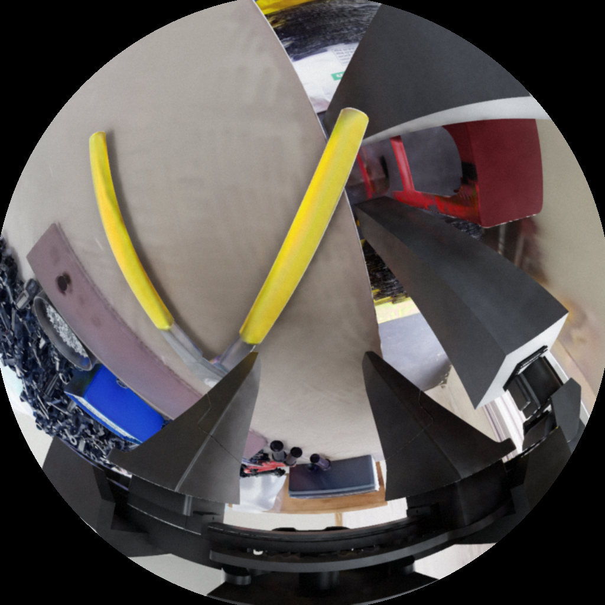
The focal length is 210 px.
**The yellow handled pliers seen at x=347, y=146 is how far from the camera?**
approx. 5.3 cm

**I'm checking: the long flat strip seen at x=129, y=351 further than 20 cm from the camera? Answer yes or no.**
no

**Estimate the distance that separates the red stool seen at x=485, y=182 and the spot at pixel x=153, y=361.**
approx. 61.2 cm

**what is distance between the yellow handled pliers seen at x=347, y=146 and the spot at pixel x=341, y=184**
approx. 1.3 cm

